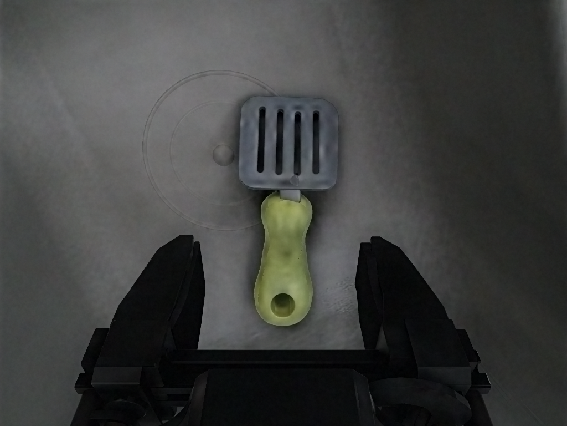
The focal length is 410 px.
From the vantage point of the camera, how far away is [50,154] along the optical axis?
14.9 centimetres

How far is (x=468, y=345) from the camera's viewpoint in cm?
10.1

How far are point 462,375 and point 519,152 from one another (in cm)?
5.3

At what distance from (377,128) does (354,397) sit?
0.352 ft

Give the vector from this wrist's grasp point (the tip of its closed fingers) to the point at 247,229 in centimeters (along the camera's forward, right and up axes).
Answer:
(2.4, -1.3, 0.8)

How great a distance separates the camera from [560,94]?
8.0 centimetres

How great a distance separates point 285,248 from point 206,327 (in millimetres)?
59

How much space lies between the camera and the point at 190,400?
0.225ft

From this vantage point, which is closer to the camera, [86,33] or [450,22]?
[450,22]

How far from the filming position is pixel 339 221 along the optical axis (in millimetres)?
162

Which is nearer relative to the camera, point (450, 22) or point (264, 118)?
point (450, 22)

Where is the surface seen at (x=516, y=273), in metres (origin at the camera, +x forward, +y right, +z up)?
(0.119, 0.067, -0.017)

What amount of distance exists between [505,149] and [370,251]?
4.7 cm

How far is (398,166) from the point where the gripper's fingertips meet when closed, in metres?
0.055

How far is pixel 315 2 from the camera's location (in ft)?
0.451

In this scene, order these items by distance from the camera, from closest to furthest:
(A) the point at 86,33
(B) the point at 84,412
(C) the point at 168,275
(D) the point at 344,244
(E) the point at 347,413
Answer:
(E) the point at 347,413, (B) the point at 84,412, (C) the point at 168,275, (A) the point at 86,33, (D) the point at 344,244

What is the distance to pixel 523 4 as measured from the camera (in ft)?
0.260

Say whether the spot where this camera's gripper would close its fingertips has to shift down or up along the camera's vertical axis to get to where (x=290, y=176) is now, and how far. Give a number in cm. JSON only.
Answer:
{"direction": "up", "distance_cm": 2.7}

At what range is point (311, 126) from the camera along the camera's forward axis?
14.2 cm

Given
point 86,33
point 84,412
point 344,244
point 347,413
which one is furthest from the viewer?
point 344,244

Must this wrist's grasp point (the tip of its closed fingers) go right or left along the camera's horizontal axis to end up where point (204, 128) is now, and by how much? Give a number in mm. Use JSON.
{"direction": "left", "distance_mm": 28}

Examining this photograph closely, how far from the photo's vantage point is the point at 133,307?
4.18 inches

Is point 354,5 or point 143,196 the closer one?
point 354,5

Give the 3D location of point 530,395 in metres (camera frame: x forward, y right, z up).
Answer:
(0.131, 0.079, -0.058)

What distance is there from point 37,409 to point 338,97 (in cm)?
14.1

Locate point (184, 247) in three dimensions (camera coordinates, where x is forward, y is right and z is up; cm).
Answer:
(12.7, -3.1, -1.1)

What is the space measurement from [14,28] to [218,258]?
10.7 centimetres
